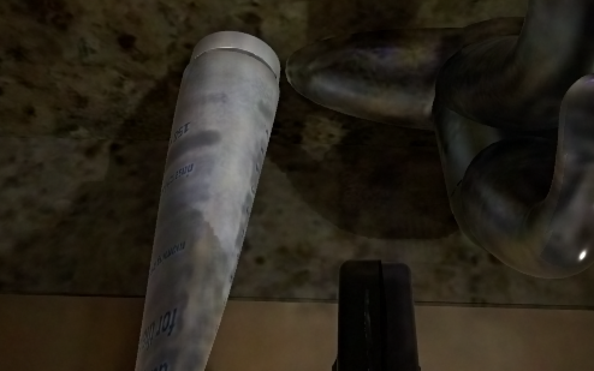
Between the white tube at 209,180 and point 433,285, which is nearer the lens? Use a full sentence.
When point 433,285 and the white tube at 209,180 are compared by distance to the camera, the closer is the white tube at 209,180.
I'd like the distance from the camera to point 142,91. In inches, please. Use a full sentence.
Measured from the camera, point 142,91 is 11.8 inches away.
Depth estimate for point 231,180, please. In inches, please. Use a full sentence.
The depth of point 231,180 is 8.7 inches.
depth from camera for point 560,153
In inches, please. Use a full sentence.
From the look of it, point 560,153 is 5.9 inches from the camera.
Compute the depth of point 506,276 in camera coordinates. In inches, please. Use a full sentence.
The camera sees point 506,276 at a depth of 10.7 inches.
